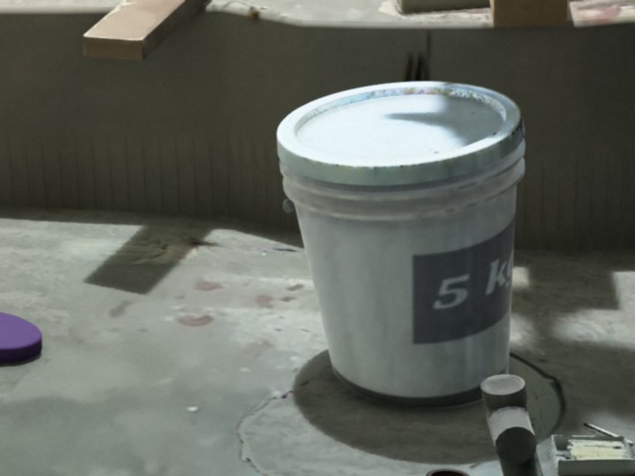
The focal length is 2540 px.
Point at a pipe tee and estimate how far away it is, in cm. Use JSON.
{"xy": [521, 458], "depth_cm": 164.0}
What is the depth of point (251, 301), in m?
1.96
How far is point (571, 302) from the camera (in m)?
1.98
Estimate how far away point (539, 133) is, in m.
2.02
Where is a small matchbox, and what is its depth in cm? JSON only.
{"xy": [615, 462], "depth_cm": 172.1}
